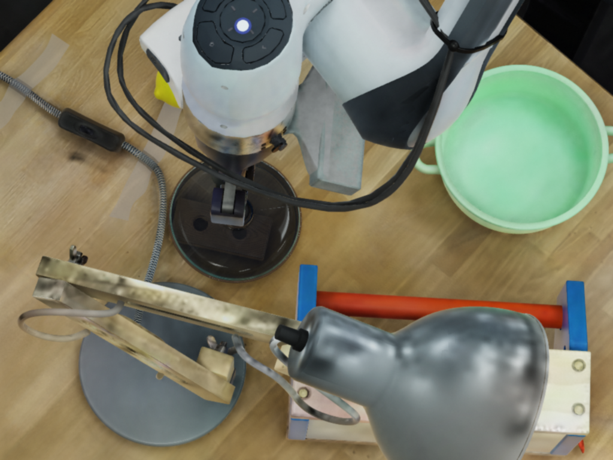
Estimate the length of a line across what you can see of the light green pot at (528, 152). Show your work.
True size ≈ 15.9 cm
Edge pixels: (470, 217), (578, 86)
Apparent size = √((578 − 470)² + (217 − 86)²) = 170 px
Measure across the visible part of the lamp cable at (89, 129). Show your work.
True size ≈ 10.6 cm
Edge pixels: (37, 104), (140, 154)
Apparent size = √((140 − 37)² + (154 − 104)²) = 114 px
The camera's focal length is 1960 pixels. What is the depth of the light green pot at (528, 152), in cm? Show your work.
Depth = focal length × true size / apparent size = 1960 × 15.9 / 170 = 183.3 cm
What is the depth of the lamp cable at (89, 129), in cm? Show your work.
Depth = focal length × true size / apparent size = 1960 × 10.6 / 114 = 182.2 cm
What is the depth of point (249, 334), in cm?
147.7
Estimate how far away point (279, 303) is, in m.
1.772
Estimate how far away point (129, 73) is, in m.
1.827
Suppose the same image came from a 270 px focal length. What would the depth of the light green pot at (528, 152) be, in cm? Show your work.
Depth = focal length × true size / apparent size = 270 × 15.9 / 170 = 25.3 cm
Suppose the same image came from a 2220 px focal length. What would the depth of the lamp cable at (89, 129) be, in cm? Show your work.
Depth = focal length × true size / apparent size = 2220 × 10.6 / 114 = 206.4 cm
